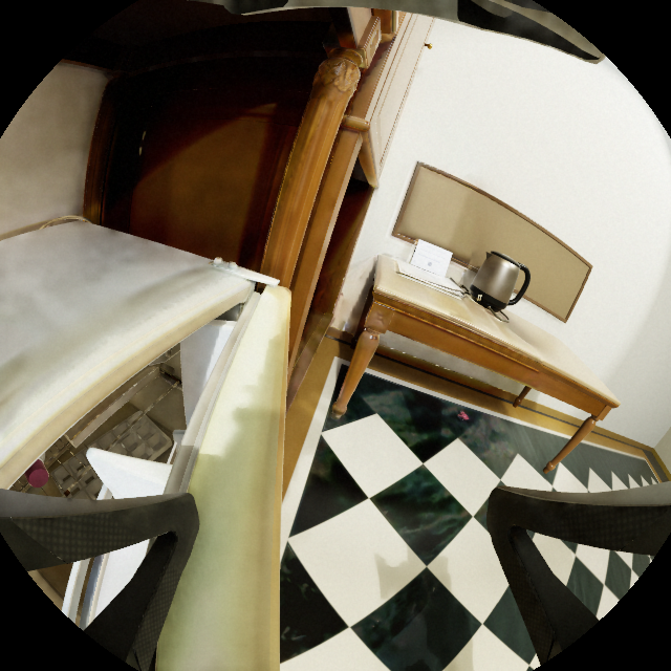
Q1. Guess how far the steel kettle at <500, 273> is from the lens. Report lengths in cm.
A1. Roughly 75.1 cm.

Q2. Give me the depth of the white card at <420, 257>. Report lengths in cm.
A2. Roughly 94.4 cm.

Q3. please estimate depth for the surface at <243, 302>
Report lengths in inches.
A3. Roughly 11.4 in.

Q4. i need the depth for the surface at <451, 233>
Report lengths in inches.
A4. Roughly 36.6 in.

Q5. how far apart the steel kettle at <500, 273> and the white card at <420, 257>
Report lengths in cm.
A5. Roughly 30.7 cm.

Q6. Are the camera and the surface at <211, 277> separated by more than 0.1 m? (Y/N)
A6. Y.

